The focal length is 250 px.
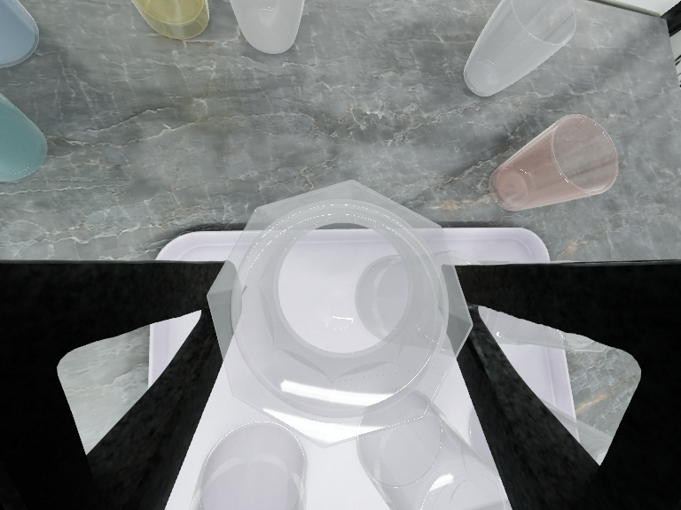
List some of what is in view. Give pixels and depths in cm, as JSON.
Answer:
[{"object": "red glass", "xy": [536, 177], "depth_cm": 23.0}, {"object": "clear glass", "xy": [330, 362], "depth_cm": 6.5}]

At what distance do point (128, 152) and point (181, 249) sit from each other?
9.8 cm

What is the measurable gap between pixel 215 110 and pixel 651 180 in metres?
0.55

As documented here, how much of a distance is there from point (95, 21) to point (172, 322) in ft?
0.91

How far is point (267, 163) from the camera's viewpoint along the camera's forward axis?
0.24m

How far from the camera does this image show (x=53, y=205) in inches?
7.96

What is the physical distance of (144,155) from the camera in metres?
0.22

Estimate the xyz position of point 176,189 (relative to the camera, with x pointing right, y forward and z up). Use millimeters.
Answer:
(-144, 222, 57)

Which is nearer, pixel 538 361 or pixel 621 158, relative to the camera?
pixel 538 361

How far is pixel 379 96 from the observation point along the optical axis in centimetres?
27.8

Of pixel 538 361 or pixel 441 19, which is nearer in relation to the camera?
pixel 538 361

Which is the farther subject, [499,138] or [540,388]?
[499,138]

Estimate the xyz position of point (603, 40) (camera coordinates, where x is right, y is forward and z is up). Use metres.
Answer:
(0.380, 0.368, 0.311)

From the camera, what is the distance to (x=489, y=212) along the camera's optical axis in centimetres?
28.6

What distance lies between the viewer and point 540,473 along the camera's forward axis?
0.05 m

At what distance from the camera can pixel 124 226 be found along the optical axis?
210 millimetres

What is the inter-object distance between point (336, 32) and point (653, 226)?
47.0 centimetres

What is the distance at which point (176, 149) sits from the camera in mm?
227
